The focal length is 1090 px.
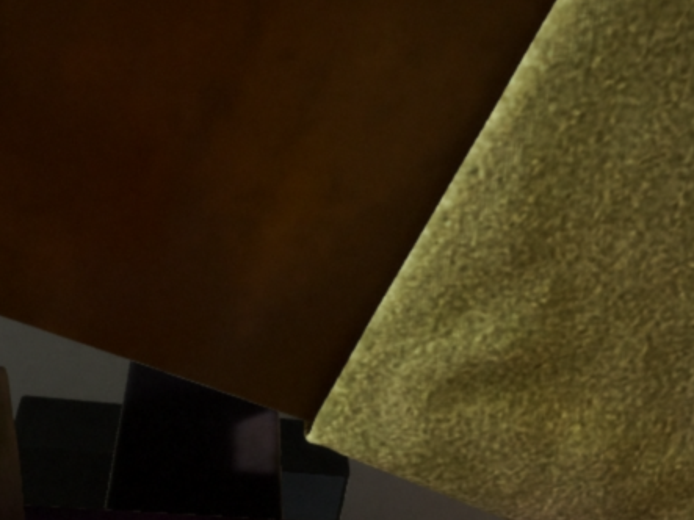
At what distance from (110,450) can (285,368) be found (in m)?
0.783

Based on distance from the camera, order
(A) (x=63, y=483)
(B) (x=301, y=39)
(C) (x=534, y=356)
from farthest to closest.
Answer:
1. (A) (x=63, y=483)
2. (C) (x=534, y=356)
3. (B) (x=301, y=39)

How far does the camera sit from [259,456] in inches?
20.35

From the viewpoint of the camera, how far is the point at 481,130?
0.343 meters

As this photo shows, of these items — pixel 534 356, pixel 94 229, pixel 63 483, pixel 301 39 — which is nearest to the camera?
pixel 301 39

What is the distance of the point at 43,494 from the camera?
44.59 inches

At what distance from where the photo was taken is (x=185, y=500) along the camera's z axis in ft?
1.579

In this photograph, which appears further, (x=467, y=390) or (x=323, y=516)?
(x=323, y=516)

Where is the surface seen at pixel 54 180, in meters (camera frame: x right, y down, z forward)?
(-0.093, -0.025, 0.343)

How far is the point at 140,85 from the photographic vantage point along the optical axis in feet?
1.086

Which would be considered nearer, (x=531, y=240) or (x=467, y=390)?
(x=531, y=240)

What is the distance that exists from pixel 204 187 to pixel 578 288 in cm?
13.1

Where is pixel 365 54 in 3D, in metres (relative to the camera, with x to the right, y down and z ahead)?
(0.006, -0.062, 0.332)

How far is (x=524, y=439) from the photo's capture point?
392mm

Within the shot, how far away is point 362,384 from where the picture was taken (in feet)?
1.254

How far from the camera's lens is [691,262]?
368 mm

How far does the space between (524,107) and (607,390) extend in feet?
0.376

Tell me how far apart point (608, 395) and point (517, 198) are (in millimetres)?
89

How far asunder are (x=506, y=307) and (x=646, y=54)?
0.310 ft

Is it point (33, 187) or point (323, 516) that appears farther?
point (323, 516)

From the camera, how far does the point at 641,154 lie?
34.8 centimetres

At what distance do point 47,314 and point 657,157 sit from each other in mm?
207

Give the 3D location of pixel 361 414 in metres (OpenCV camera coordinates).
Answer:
(0.005, 0.055, 0.386)
